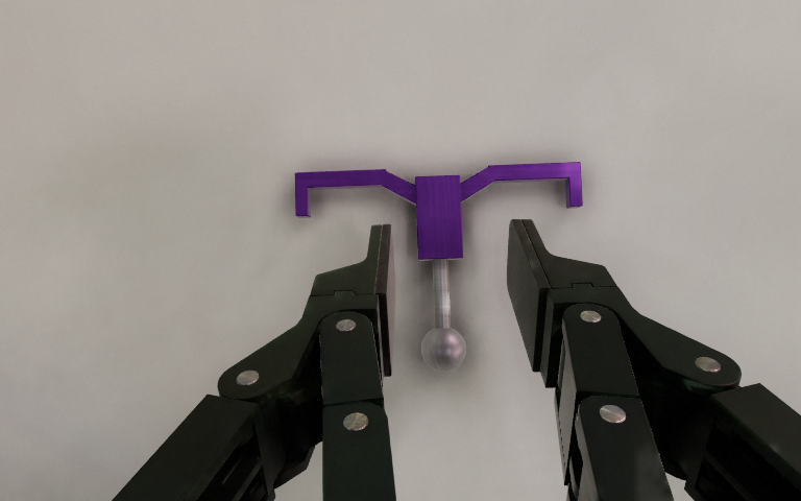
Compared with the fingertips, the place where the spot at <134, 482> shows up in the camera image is lower.
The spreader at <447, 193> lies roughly 28mm from the fingertips.
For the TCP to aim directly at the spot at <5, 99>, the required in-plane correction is 144mm left and 29mm up.
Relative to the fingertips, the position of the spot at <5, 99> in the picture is higher.
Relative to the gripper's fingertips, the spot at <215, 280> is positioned 75mm left, 23mm down and 23mm forward.
